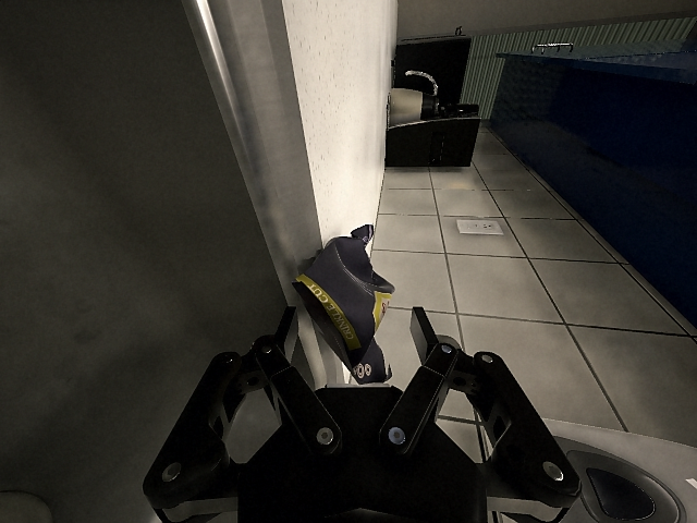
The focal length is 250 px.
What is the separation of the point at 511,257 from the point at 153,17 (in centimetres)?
74.4

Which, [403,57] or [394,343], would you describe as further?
[403,57]

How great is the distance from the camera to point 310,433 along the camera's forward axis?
8.7cm

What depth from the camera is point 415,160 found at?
106.2 cm

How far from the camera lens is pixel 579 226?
2.368 feet

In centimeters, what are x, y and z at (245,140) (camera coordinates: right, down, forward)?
(-4.4, -5.2, 10.6)

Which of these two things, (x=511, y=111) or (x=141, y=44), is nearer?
(x=141, y=44)

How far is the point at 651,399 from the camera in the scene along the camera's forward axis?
1.236 feet

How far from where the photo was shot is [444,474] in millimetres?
82

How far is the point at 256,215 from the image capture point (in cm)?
12.8

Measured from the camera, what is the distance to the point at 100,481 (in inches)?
6.74

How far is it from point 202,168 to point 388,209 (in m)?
0.793

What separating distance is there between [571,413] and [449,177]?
896 mm

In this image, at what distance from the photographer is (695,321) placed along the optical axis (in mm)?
460

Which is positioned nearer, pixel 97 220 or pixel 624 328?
pixel 97 220

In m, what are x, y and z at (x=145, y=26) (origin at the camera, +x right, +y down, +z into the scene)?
(-0.068, -0.079, 0.083)

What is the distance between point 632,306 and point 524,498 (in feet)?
2.204
